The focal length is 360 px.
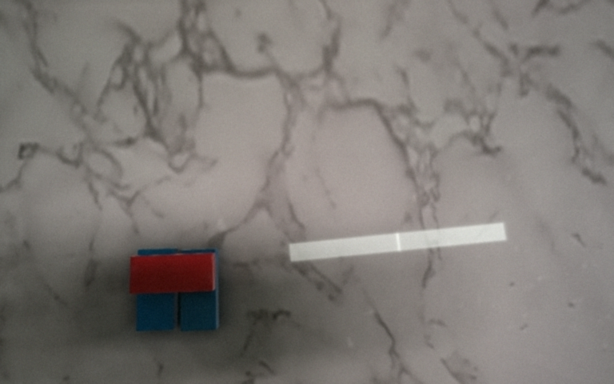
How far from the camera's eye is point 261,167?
0.686 ft

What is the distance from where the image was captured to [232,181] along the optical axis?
20.8cm

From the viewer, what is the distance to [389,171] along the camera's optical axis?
8.30 inches

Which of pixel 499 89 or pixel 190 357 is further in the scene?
pixel 499 89

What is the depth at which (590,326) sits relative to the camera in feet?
0.671

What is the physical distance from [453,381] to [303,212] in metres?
0.126

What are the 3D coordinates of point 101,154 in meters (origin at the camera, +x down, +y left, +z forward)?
(-0.022, 0.119, 0.208)

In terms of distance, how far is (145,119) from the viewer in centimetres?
21.0

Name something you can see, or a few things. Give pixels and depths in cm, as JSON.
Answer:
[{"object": "blue block", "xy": [200, 307], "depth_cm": 19.3}, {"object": "red block", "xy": [183, 276], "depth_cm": 18.8}]

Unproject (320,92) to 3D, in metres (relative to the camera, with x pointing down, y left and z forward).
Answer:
(-0.060, -0.008, 0.215)

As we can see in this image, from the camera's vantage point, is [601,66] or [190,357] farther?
[601,66]

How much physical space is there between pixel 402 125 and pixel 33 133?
8.47 inches

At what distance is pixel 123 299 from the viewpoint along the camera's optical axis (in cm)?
20.0

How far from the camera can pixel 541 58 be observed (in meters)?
0.221

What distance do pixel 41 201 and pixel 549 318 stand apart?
0.297 metres

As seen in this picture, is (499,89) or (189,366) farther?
(499,89)

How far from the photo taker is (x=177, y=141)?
8.25 inches

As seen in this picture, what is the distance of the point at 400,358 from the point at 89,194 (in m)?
0.199
